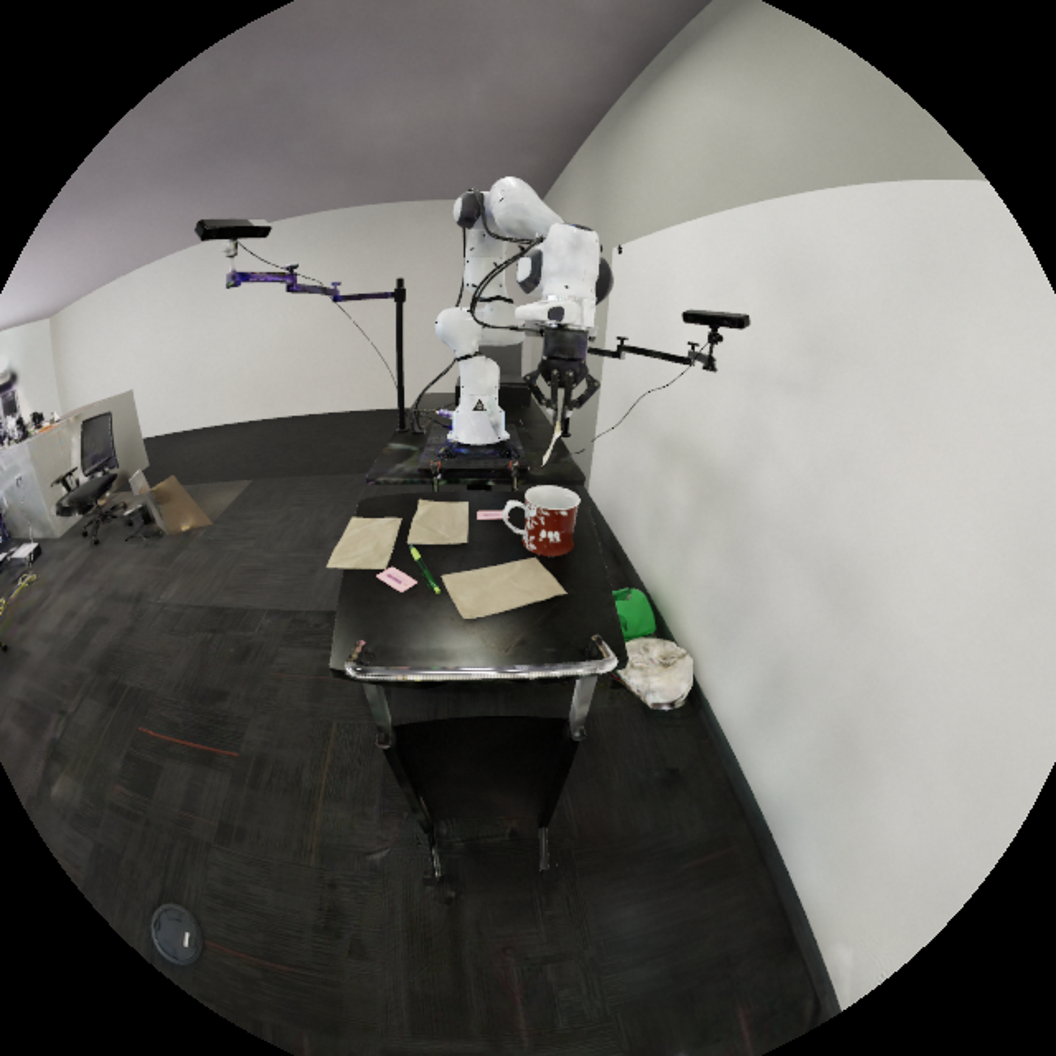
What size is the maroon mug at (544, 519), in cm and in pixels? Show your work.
Actual size: about 11.9 cm
Endpoints: (503, 514), (574, 524)
Size in pixels = sqrt((574 - 503)^2 + (524 - 514)^2) = 72 px
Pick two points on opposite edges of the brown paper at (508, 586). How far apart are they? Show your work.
Actual size: about 16.3 cm
Endpoints: (452, 598), (554, 578)
Size in pixels = sqrt((554 - 452)^2 + (598 - 578)^2) = 104 px
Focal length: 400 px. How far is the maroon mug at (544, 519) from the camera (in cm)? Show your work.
Depth = focal length * actual size / size in pixels = 400 * 11.9 / 72 = 66.1 cm
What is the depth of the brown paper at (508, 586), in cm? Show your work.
Depth = focal length * actual size / size in pixels = 400 * 16.3 / 104 = 62.7 cm
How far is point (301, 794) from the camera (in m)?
1.021
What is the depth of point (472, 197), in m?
0.701
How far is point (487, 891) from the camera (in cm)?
83.3
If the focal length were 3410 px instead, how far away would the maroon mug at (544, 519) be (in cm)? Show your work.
Depth = focal length * actual size / size in pixels = 3410 * 11.9 / 72 = 563.6 cm
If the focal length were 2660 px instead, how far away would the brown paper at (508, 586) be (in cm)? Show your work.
Depth = focal length * actual size / size in pixels = 2660 * 16.3 / 104 = 416.9 cm
